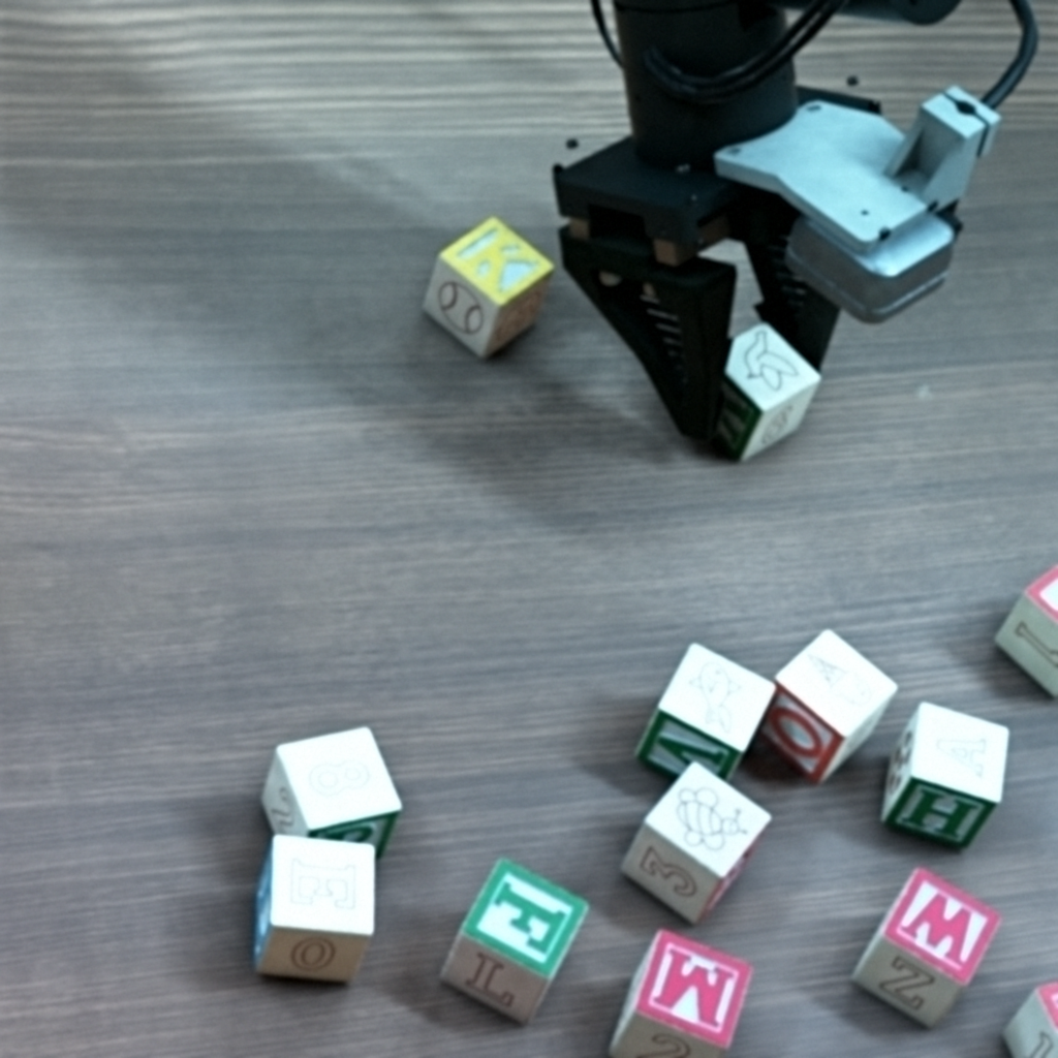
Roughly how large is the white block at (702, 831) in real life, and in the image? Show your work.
Real size ≈ 4.1 cm
Edges: (656, 895), (733, 789)
Size in pixels = √((733 − 656)² + (895 − 789)²) = 131 px
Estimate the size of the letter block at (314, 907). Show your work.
Real size ≈ 4.1 cm
Edges: (308, 977), (321, 841)
Size in pixels = √((321 − 308)² + (977 − 841)²) = 137 px
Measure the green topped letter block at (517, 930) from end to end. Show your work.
Real size ≈ 4.1 cm
Edges: (481, 1000), (545, 880)
Size in pixels = √((545 − 481)² + (1000 − 880)²) = 136 px
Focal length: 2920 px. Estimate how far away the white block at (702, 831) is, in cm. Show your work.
Depth = focal length × real size / size in pixels = 2920 × 4.1 / 131 = 91.4 cm
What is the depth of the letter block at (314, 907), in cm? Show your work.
Depth = focal length × real size / size in pixels = 2920 × 4.1 / 137 = 87.4 cm
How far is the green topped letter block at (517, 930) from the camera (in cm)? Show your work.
Depth = focal length × real size / size in pixels = 2920 × 4.1 / 136 = 88.0 cm
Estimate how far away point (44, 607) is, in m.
0.928
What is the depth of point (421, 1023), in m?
0.870
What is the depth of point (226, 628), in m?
0.940
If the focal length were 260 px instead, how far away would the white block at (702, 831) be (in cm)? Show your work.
Depth = focal length × real size / size in pixels = 260 × 4.1 / 131 = 8.1 cm
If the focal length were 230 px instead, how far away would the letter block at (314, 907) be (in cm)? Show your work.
Depth = focal length × real size / size in pixels = 230 × 4.1 / 137 = 6.9 cm
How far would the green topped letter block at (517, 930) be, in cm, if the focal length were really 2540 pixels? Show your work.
Depth = focal length × real size / size in pixels = 2540 × 4.1 / 136 = 76.6 cm
